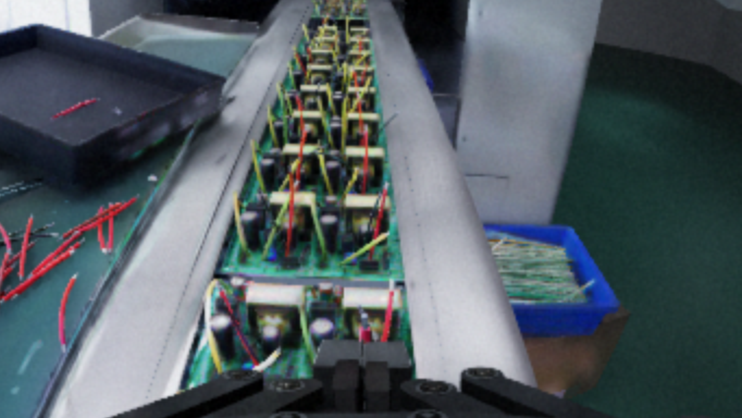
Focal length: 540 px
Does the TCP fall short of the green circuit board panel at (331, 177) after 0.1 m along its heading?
yes

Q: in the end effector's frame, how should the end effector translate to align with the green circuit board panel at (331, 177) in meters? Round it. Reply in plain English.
0.02 m to the left and 0.05 m up in the gripper's own frame.

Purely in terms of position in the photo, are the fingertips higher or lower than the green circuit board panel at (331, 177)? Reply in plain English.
In the photo, the fingertips appear lower than the green circuit board panel at (331, 177).

